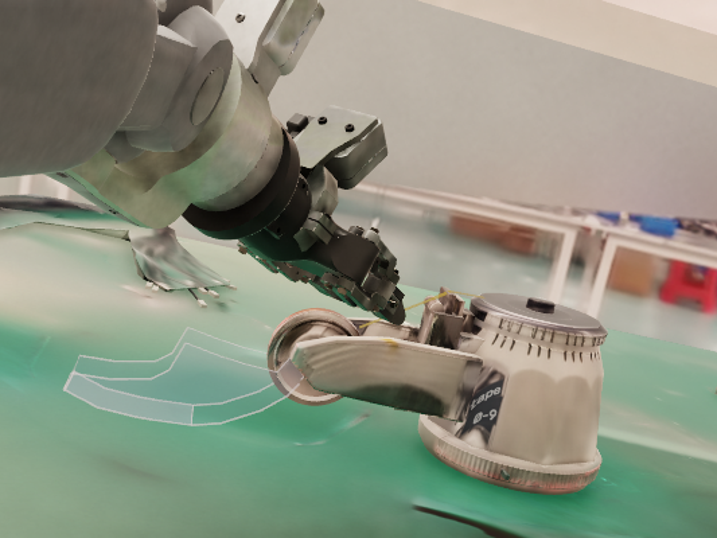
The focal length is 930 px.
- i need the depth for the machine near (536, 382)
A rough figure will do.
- I'd estimate 30 in.
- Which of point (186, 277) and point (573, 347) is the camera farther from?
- Probably point (186, 277).
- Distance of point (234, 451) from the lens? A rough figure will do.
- Close to 29 in.
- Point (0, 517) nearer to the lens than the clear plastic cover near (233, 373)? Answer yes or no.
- Yes.
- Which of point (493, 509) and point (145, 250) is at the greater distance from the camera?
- That would be point (145, 250).
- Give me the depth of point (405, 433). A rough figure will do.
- It's about 34 in away.
